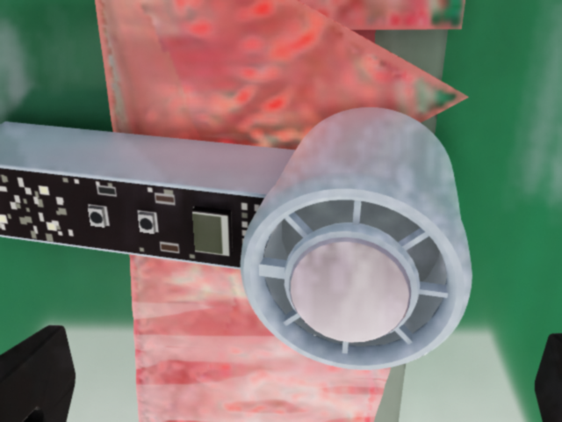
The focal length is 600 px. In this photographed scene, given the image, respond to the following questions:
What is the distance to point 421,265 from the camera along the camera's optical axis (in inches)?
6.57

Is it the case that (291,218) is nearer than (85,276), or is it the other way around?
(291,218)

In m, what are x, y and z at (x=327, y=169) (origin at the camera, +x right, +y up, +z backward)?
(0.011, 0.010, -0.141)

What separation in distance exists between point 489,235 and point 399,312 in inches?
3.72

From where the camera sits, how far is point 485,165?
209mm

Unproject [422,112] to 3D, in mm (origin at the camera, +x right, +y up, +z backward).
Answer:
(44, 31, -188)

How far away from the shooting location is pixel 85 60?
0.194 metres

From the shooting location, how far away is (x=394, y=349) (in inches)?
6.18

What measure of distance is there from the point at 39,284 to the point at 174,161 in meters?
0.101

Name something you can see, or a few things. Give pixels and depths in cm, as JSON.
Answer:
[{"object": "handheld fan", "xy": [304, 228], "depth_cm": 14.6}]

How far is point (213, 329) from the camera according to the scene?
239 millimetres

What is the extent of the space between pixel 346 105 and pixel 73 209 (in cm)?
8.9

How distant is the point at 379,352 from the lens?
159 mm

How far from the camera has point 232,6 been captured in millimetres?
176

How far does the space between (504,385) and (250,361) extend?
4.40 inches

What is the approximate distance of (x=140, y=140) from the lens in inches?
7.57

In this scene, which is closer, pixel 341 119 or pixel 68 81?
pixel 341 119

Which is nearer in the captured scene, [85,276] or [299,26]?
[299,26]
